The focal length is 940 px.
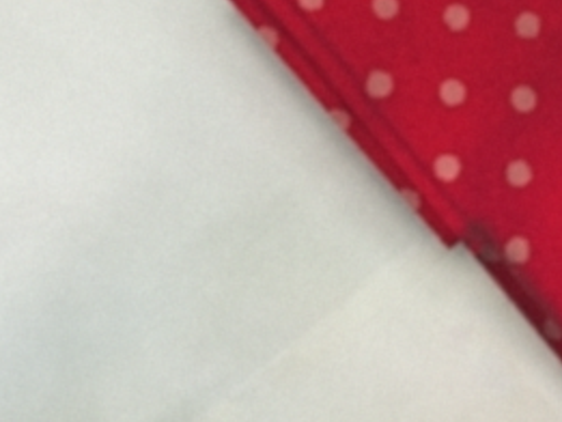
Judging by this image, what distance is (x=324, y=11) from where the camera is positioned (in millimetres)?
315

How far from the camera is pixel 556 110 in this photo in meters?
0.33

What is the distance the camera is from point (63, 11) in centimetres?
32.4

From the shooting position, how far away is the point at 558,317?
0.33m

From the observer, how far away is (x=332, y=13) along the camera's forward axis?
0.32m

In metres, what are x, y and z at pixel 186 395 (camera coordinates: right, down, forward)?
(-0.033, 0.064, 0.321)

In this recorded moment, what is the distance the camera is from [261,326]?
327 mm

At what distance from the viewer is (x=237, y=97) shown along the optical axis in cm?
33.1

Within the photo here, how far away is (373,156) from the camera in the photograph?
12.64 inches

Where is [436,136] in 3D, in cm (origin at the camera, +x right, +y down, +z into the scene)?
(5.1, -2.5, 32.0)

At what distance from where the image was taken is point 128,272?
32.1 cm
